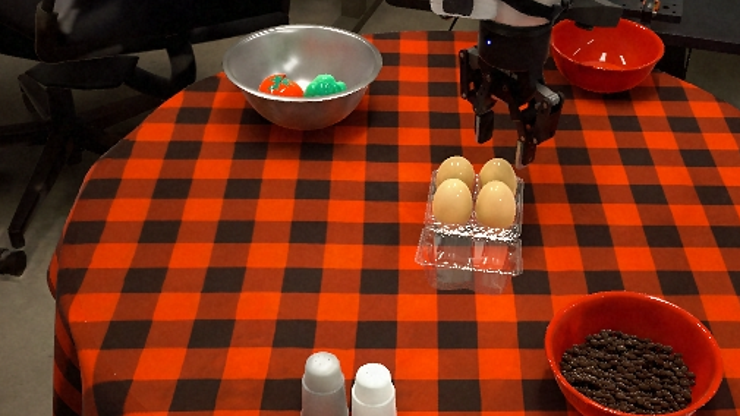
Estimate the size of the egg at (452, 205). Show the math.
Physical size ≈ 4.8 cm
Opposite edges: (452, 179), (452, 222)
Apparent size = 222 - 179 = 43 px
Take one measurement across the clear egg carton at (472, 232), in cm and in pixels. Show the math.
Physical size ≈ 10.5 cm
Opposite edges: (422, 229), (518, 236)
Apparent size = √((518 - 422)² + (236 - 229)²) = 96 px
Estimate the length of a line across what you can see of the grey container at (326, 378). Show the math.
Physical size ≈ 3.8 cm
Opposite edges: (302, 392), (345, 392)
Apparent size = 345 - 302 = 43 px
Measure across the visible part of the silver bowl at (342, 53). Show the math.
Physical size ≈ 18.0 cm
Opposite edges: (227, 77), (375, 77)
Apparent size = 375 - 227 = 148 px
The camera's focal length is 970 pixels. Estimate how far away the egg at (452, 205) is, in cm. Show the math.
Depth = focal length · physical size / apparent size = 970 · 4.8 / 43 = 108.3 cm
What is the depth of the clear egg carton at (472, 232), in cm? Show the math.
Depth = focal length · physical size / apparent size = 970 · 10.5 / 96 = 106.1 cm
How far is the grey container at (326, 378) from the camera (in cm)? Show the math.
Depth = focal length · physical size / apparent size = 970 · 3.8 / 43 = 85.7 cm
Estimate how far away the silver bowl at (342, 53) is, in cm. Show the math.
Depth = focal length · physical size / apparent size = 970 · 18.0 / 148 = 118.0 cm
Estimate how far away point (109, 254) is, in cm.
103.2
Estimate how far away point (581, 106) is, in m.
1.322
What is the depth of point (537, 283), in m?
1.034
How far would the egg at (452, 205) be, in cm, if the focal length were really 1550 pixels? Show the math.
Depth = focal length · physical size / apparent size = 1550 · 4.8 / 43 = 173.0 cm
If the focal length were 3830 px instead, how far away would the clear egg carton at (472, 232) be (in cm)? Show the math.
Depth = focal length · physical size / apparent size = 3830 · 10.5 / 96 = 418.9 cm
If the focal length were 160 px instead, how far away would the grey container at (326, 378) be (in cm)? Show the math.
Depth = focal length · physical size / apparent size = 160 · 3.8 / 43 = 14.1 cm
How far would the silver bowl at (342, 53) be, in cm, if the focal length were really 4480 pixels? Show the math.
Depth = focal length · physical size / apparent size = 4480 · 18.0 / 148 = 544.9 cm
